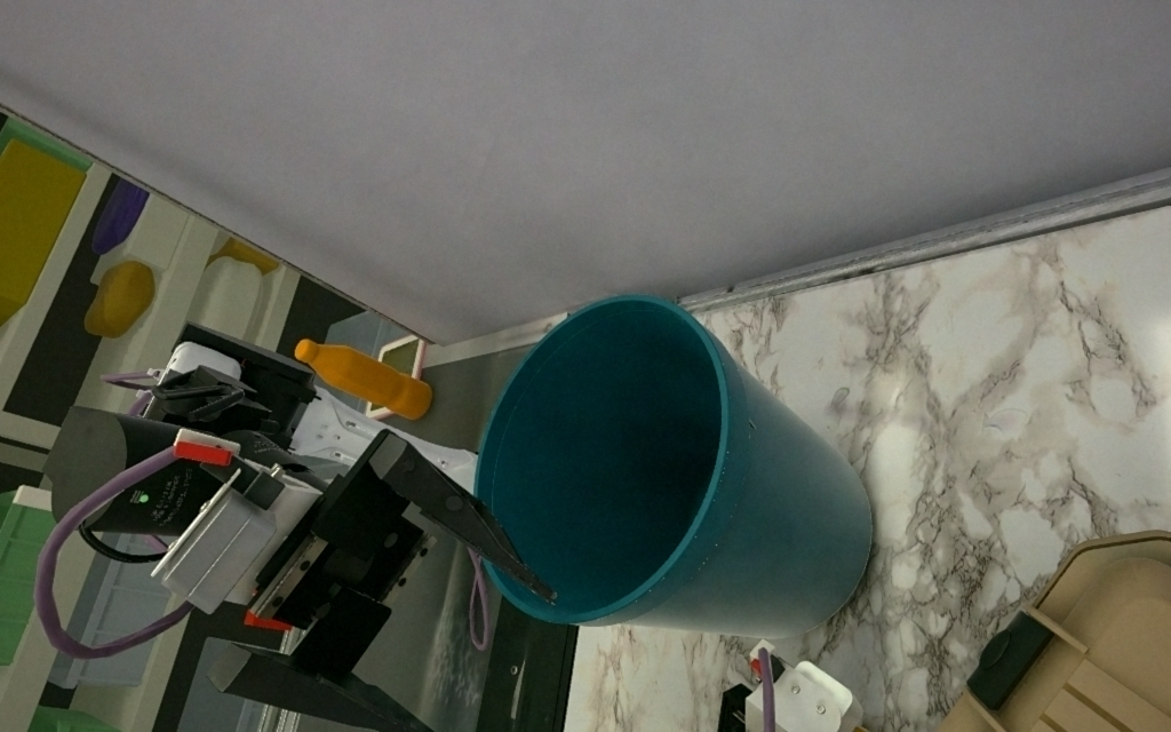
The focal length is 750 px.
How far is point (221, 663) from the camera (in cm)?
33.9
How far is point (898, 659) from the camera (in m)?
0.607
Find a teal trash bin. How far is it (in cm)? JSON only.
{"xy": [718, 499], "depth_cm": 45.7}
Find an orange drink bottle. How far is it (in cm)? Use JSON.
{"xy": [397, 392], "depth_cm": 117.5}
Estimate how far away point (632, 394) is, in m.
0.687
